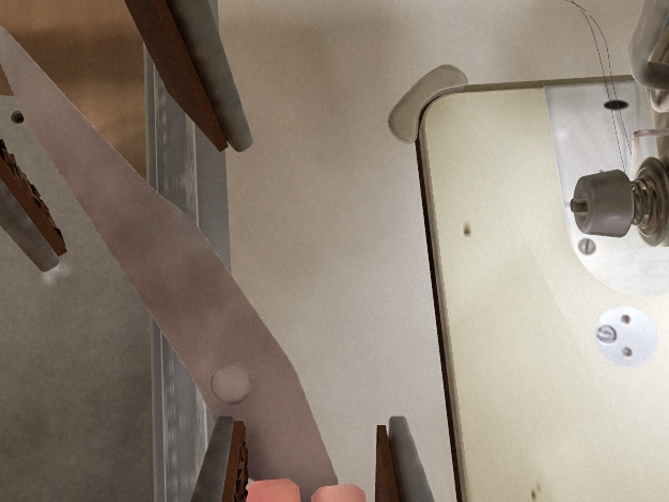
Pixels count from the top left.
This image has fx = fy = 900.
Operator: I want to know how far the large scissors at pixel (x=288, y=458) is from the camera.
Robot: 0.208 m
Operator: The spot at pixel (x=265, y=343) and the spot at pixel (x=13, y=208): which is further from the camera?
Robot: The spot at pixel (x=265, y=343)
Operator: The spot at pixel (x=224, y=96) and the spot at pixel (x=594, y=175): which one is nearer to the camera?
Robot: The spot at pixel (x=224, y=96)
Operator: Quick one: depth of the spot at pixel (x=493, y=170)?
Robot: 0.384 m
Operator: Would you say the spot at pixel (x=49, y=340) lies more than 0.47 m from where the camera is? Yes or no?
Robot: Yes
Operator: Measure the straight-line distance from the spot at pixel (x=493, y=170) to the large scissors at pixel (x=288, y=458).
Robot: 0.209 m
Operator: Please report the distance between the lens and the spot at pixel (x=515, y=97).
Robot: 0.394 m
